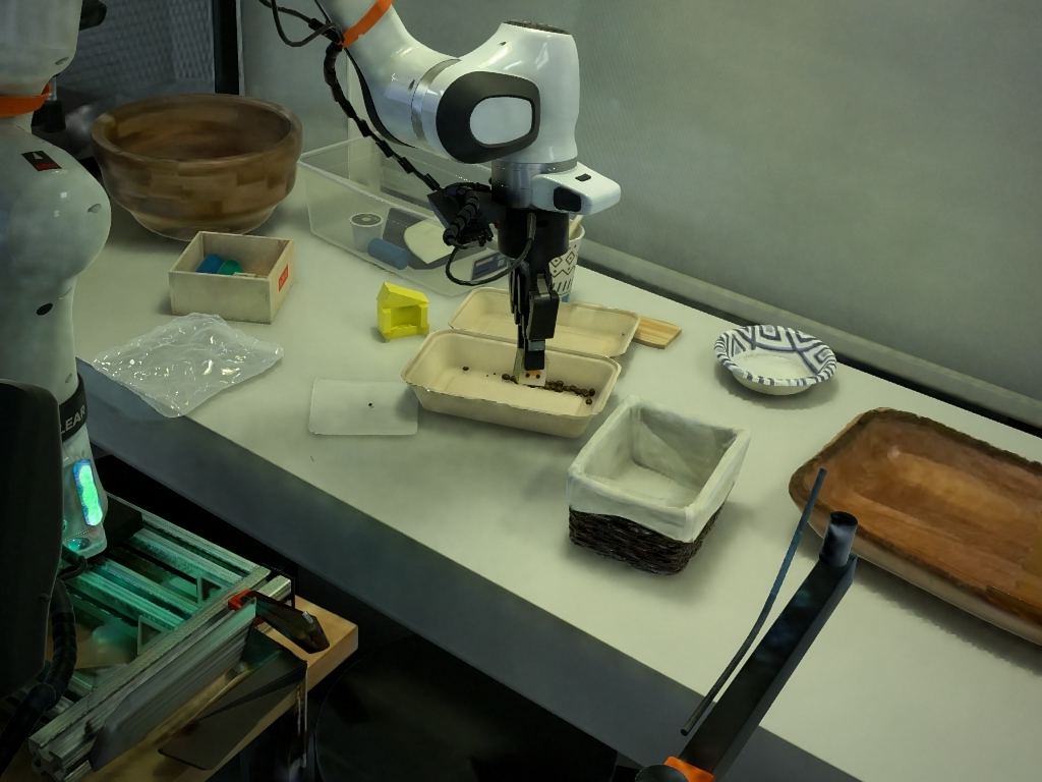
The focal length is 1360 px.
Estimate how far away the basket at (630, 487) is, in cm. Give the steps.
True size ≈ 15.9 cm
Edges: (577, 456), (722, 509)
Size in pixels = √((722 − 577)² + (509 − 456)²) = 154 px
Distance from the camera = focal length × true size ÷ size in pixels = 1360 × 15.9 ÷ 154 = 140.4 cm
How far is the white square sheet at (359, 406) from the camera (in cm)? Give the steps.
True size ≈ 12.6 cm
Edges: (310, 406), (418, 408)
Size in pixels = √((418 − 310)² + (408 − 406)²) = 108 px
Distance from the camera = focal length × true size ÷ size in pixels = 1360 × 12.6 ÷ 108 = 158.7 cm
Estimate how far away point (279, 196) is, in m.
1.955
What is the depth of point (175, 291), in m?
1.759
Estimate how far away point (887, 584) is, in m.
1.366
